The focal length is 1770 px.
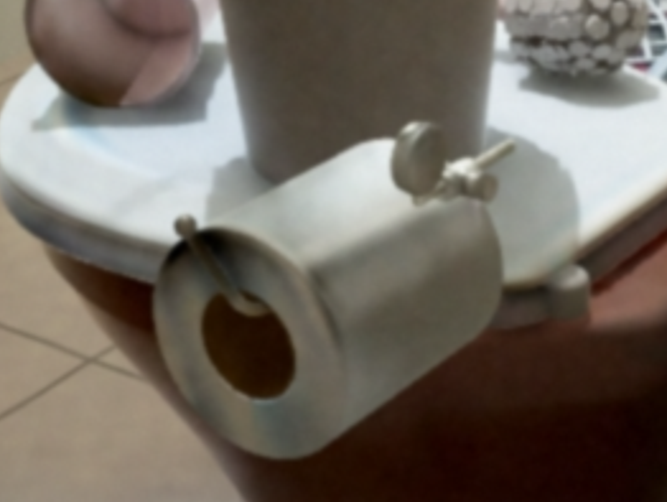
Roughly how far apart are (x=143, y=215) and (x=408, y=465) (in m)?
0.199

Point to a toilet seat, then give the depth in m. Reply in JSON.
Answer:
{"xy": [113, 251], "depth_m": 0.979}

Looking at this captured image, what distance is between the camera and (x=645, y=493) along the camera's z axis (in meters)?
0.995

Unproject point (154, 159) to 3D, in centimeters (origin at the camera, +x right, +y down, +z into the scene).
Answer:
(-10.1, -5.2, 101.4)

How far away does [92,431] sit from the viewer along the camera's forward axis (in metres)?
1.532

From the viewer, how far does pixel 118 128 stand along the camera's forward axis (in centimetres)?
105.5

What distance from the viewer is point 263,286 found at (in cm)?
63.3

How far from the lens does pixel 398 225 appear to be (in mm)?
657

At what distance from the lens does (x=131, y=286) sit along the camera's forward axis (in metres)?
1.011

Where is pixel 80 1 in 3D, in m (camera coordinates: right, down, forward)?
(-0.161, -0.159, 1.144)

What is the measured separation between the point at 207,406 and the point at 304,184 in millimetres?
91

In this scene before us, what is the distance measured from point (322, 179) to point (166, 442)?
87.3 cm

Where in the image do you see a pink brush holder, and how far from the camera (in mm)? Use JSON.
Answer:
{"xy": [138, 29], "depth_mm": 1178}

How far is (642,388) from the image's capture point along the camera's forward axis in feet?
3.053

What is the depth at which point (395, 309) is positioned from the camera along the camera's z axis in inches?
25.28
